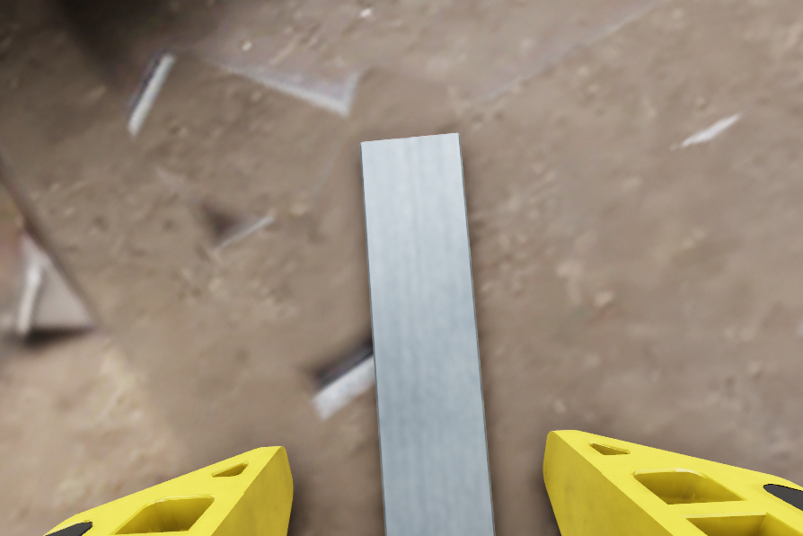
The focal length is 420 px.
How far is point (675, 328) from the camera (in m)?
0.096
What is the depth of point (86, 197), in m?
0.107
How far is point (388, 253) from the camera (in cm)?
9.8
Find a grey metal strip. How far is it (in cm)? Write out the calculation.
Position in the image: (410, 183)
Endpoints: (381, 462), (488, 453)
Apparent span = √((488 − 381)² + (462 − 453)²) = 107 px
Real span ≈ 2.4 cm
Depth = focal length × real span / apparent span = 420 × 2.4 / 107 = 9.4 cm
